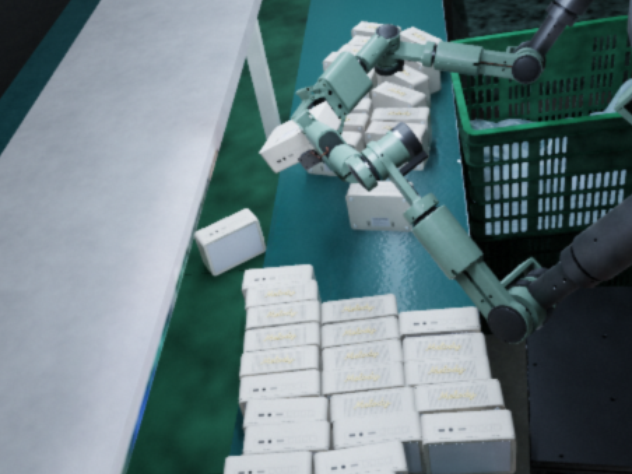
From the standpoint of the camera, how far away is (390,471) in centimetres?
115.4

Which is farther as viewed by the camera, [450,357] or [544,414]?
[544,414]

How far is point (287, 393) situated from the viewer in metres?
1.298

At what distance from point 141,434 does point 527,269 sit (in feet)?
2.510

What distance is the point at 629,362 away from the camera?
1811 millimetres

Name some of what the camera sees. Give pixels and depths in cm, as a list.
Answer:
- white speaker (238, 228): 171.8 cm
- green plastic crate (604, 150): 186.2 cm

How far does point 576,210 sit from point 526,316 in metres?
0.952

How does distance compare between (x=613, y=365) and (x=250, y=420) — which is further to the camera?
(x=613, y=365)

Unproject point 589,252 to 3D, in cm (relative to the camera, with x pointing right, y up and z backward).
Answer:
(36.4, -2.1, -104.7)

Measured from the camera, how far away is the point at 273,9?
9.279 feet

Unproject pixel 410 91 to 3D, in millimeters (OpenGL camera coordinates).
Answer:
(237, 366, -1975)

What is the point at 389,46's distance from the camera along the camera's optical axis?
5.600ft

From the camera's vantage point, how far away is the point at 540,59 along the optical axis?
1.675m

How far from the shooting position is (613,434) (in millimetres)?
1676

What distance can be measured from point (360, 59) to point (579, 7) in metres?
0.461

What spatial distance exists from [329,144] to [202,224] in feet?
2.296

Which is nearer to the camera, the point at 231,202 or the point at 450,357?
the point at 450,357

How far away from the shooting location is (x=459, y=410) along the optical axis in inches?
48.27
